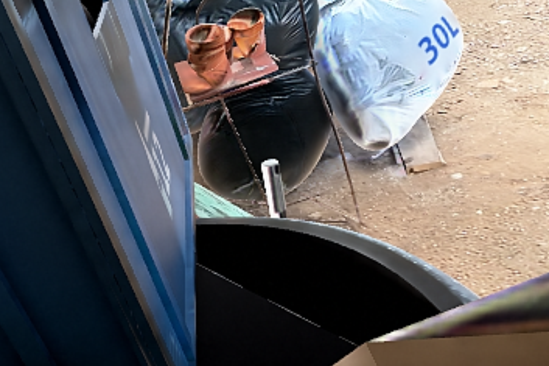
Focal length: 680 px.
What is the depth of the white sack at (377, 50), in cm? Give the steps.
Real size ≈ 45.3 cm
Edges: (328, 0), (431, 104)
Size in the image = √((431 − 328)² + (104 − 0)²) = 146 px
Depth = focal length × real size / size in the image = 680 × 45.3 / 146 = 211.0 cm
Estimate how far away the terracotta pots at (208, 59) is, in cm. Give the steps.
Real size ≈ 15.4 cm
Edges: (201, 23), (214, 88)
Size in the image = √((214 − 201)² + (88 − 23)²) = 66 px
Depth = focal length × real size / size in the image = 680 × 15.4 / 66 = 158.7 cm
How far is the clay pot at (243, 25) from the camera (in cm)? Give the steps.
Real size ≈ 12.2 cm
Edges: (244, 7), (248, 57)
Size in the image = √((248 − 244)² + (57 − 7)²) = 50 px
Depth = focal length × real size / size in the image = 680 × 12.2 / 50 = 165.9 cm
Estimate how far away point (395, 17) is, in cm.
203.2
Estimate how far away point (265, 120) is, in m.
2.088
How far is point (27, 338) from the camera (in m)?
0.325
